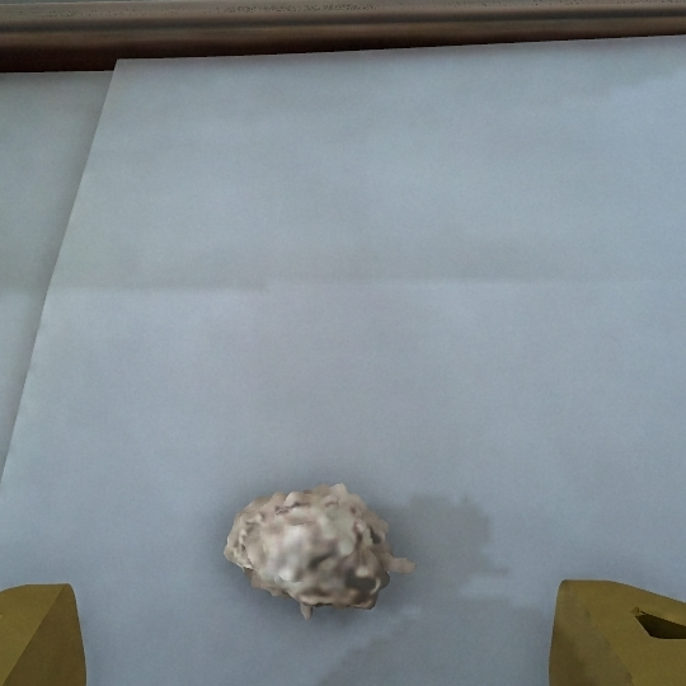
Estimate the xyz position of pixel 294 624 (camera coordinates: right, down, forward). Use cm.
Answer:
(-0.6, 3.5, 12.3)

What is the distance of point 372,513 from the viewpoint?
0.121 meters

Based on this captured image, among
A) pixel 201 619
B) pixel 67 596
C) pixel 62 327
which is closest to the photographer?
pixel 67 596

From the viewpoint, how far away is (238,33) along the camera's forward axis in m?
0.213

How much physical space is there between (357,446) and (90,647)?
0.046 metres

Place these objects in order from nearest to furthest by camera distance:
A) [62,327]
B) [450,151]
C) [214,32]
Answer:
1. [62,327]
2. [450,151]
3. [214,32]

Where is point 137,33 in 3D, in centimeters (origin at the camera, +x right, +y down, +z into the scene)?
(-4.6, -6.9, 21.1)

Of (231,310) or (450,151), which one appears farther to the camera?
(450,151)

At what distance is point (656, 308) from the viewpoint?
0.525ft

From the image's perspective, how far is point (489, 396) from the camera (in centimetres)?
14.7

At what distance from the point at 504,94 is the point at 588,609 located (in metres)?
0.145

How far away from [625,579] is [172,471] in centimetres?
6.2

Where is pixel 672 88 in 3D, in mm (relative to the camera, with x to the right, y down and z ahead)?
(70, -54, 208)

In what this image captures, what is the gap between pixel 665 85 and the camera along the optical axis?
209mm

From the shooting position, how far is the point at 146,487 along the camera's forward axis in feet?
0.444

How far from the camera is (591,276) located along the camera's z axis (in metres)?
0.165

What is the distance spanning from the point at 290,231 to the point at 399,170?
28mm

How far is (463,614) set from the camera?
12.5 centimetres

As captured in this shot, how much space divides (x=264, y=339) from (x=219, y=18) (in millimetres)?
97

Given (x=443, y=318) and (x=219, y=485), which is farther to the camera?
(x=443, y=318)

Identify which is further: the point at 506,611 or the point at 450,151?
the point at 450,151

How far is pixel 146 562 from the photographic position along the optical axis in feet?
0.419

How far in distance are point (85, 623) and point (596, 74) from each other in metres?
0.156
